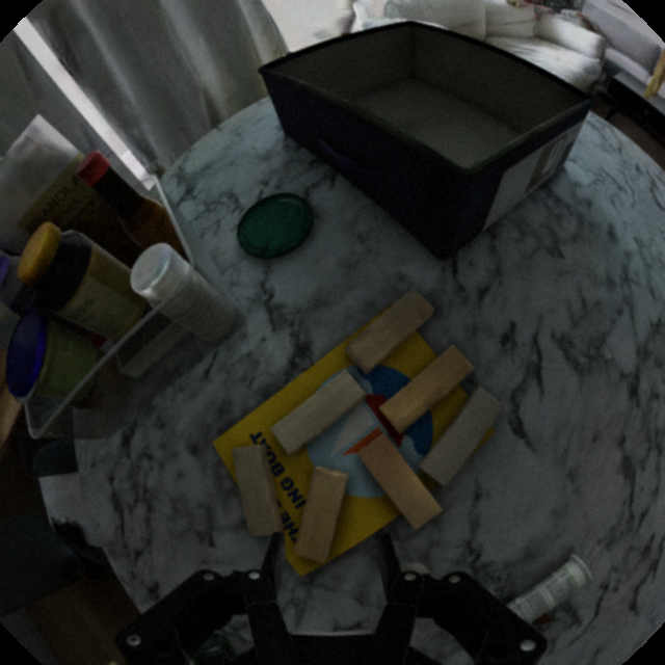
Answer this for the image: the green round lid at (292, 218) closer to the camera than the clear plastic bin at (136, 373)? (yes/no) No
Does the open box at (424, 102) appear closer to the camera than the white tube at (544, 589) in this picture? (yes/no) No
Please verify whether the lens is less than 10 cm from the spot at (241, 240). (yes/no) No
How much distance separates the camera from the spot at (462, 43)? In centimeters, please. 25.3 cm
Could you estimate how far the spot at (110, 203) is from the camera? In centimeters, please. 17.7 cm
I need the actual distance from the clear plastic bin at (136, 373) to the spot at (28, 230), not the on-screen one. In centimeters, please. 17.9 cm
